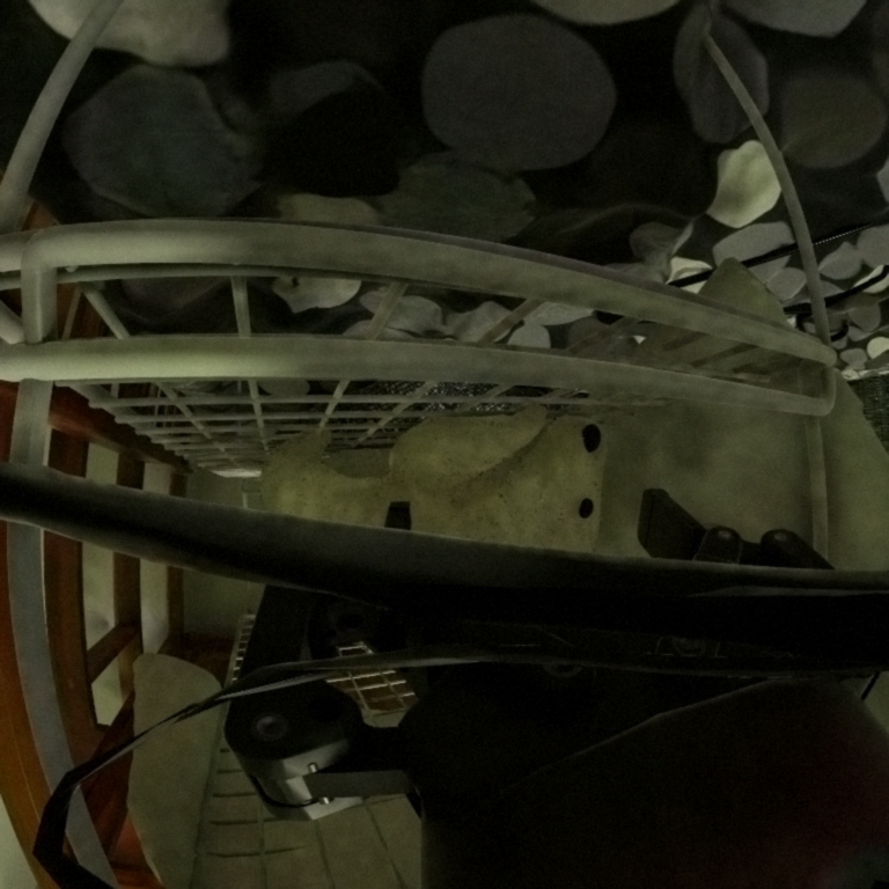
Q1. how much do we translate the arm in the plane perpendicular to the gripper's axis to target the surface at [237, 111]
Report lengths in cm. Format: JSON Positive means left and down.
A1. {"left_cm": 12.8, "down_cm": -17.7}

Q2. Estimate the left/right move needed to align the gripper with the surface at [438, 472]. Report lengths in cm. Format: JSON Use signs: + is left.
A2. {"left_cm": 3.3}

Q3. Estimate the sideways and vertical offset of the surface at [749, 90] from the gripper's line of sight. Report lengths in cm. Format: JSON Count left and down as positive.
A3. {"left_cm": -12.3, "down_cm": -20.0}

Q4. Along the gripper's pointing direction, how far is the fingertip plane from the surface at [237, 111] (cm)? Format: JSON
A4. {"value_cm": 4.7}

